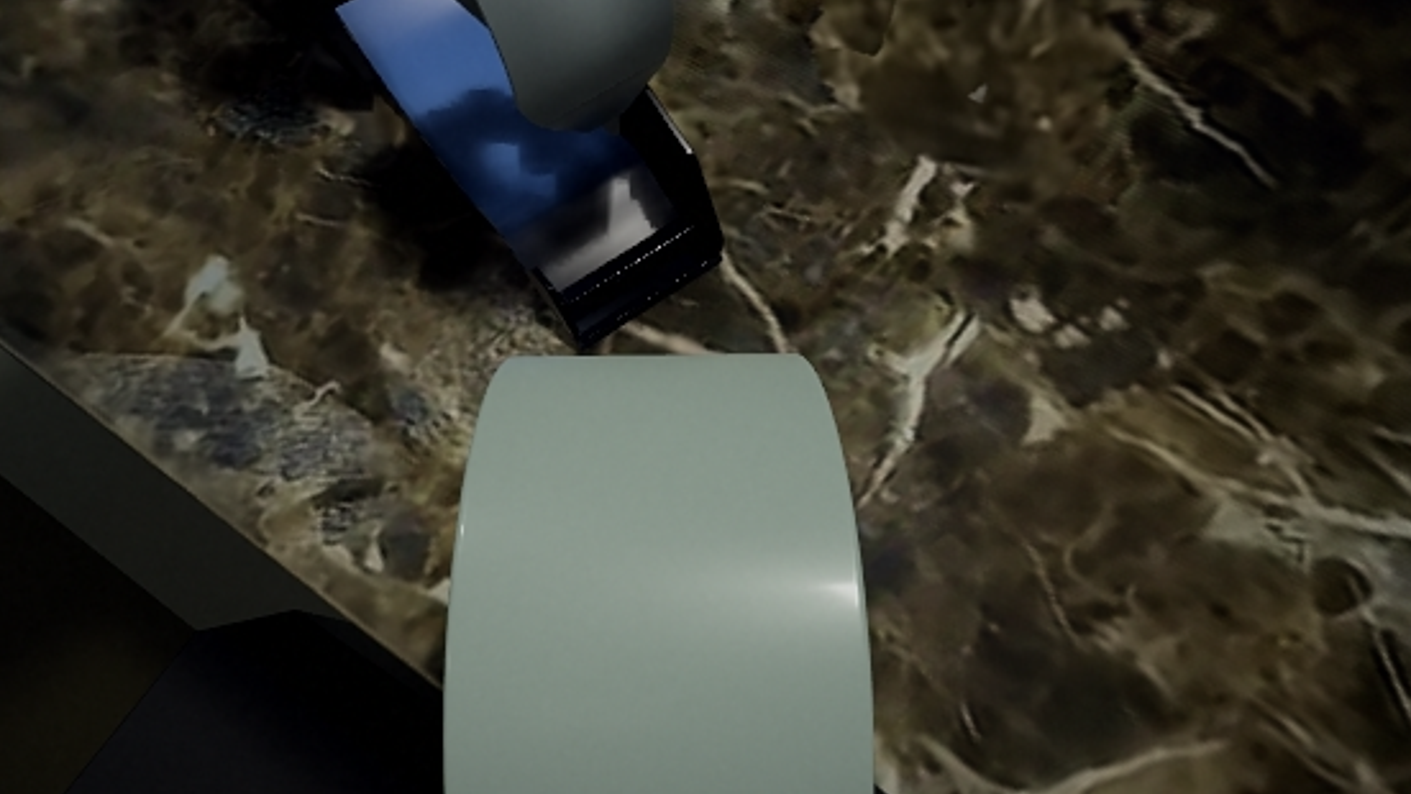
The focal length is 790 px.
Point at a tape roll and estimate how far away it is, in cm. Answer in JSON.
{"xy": [705, 605], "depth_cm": 9.0}
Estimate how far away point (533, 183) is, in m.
0.247
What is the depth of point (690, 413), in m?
0.105
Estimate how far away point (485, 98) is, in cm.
26.3
